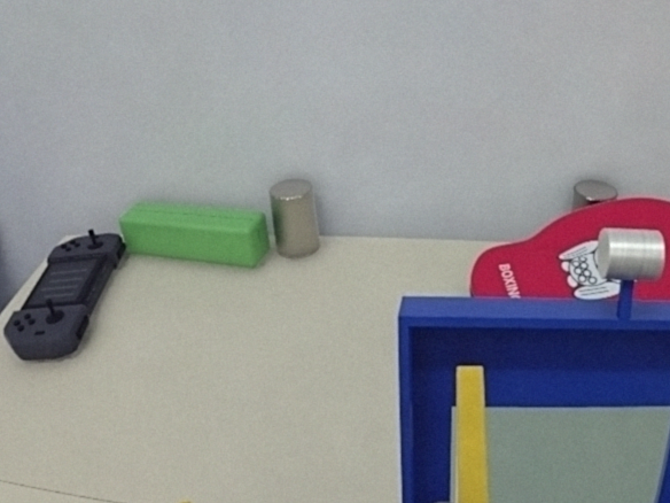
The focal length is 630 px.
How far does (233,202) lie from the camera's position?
2.568ft

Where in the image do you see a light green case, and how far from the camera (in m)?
[186, 227], 0.723 m

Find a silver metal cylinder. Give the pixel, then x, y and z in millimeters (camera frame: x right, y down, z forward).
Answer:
(290, 215), at (-50, -40, 704)

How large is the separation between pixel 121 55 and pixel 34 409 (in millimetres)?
404

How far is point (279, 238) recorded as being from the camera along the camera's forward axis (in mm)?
728

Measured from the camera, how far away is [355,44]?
64.5 centimetres

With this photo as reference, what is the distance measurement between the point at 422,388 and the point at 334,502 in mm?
267

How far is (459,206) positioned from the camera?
72.2 centimetres

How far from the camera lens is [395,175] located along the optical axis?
28.28 inches

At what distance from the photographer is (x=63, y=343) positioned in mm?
610

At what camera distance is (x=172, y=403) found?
0.55m

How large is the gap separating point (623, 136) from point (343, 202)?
1.089 feet

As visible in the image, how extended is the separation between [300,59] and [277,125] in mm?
85

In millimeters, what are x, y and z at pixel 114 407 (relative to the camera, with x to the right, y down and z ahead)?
(-211, 139, 556)

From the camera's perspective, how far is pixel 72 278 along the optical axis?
700 millimetres

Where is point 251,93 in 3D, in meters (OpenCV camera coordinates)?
(-0.097, -0.178, 0.699)
